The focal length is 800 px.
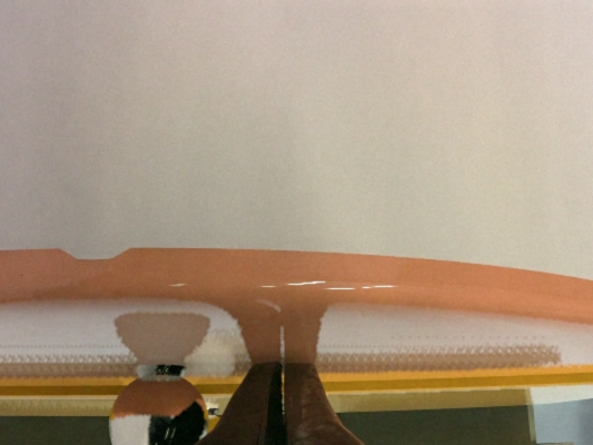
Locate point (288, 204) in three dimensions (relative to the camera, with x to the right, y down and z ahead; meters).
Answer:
(-0.001, -0.002, 0.101)

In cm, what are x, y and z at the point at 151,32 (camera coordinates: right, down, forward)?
(-1.9, -2.5, 10.5)

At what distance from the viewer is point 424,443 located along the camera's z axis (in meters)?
0.293

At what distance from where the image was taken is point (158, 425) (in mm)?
134

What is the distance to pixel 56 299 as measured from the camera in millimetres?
96

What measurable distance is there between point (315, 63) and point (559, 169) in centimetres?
4.2

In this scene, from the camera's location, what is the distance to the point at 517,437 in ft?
0.851

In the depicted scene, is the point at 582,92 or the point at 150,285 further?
the point at 582,92

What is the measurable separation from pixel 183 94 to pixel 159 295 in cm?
2.6

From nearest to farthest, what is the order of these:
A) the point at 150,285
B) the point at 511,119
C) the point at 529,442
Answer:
the point at 150,285
the point at 511,119
the point at 529,442

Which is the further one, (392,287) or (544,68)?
(544,68)

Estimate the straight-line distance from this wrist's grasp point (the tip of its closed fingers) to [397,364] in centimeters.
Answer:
2.3

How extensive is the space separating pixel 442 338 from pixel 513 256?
19mm

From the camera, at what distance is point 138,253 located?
0.096 metres

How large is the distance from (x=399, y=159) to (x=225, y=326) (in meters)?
0.033

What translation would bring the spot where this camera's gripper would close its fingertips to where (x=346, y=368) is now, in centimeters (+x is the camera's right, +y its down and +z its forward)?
(1.3, 0.4, 1.0)

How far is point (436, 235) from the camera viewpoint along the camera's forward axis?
106 millimetres

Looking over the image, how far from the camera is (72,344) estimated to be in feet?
0.395

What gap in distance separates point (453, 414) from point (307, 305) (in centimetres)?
20.2

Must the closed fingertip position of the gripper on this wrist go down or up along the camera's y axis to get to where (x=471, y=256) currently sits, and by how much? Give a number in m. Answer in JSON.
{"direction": "up", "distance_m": 0.019}

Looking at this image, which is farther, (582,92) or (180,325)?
(582,92)

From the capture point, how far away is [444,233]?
0.350ft

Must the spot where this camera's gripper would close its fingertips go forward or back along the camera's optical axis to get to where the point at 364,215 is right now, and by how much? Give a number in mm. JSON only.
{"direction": "back", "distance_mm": 40}

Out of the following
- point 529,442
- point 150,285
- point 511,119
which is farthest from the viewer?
point 529,442

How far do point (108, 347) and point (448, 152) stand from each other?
59mm

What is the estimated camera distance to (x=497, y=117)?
0.383 feet

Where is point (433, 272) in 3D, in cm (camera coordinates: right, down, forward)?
(1.8, 0.6, 10.4)
